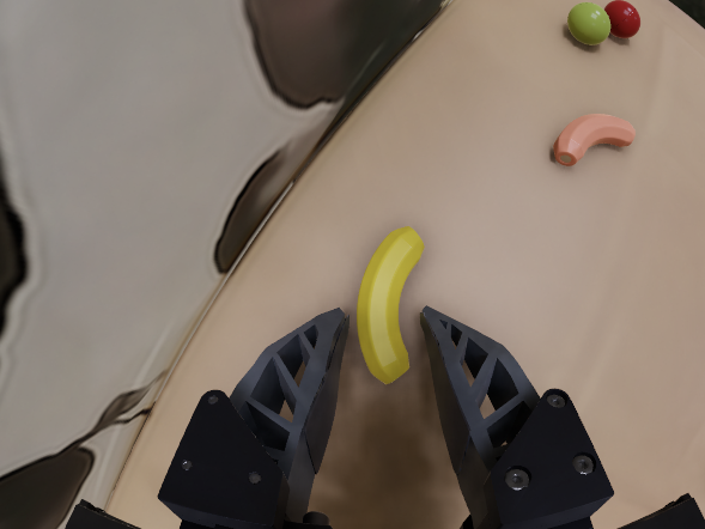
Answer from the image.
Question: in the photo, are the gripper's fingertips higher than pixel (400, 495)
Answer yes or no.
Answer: Yes.

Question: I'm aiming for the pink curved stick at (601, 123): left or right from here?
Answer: The pink curved stick at (601, 123)? right.

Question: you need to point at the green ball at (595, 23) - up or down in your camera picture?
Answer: Up, toward the green ball at (595, 23).

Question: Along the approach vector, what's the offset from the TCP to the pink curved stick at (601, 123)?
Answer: About 6.7 centimetres.

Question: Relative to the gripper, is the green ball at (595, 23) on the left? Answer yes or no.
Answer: no

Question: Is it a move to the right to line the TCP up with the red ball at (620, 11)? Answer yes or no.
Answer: yes

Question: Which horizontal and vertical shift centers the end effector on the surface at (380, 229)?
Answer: Needs 0.2 centimetres left and 2.1 centimetres up to point at the surface at (380, 229).

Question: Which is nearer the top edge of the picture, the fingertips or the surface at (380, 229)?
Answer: The surface at (380, 229) is closer to the top edge than the fingertips.

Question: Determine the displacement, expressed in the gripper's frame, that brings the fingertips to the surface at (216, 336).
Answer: Using the gripper's own axes, the move from the fingertips to the surface at (216, 336) is 8.0 centimetres left, 1.9 centimetres down and 0.5 centimetres forward.

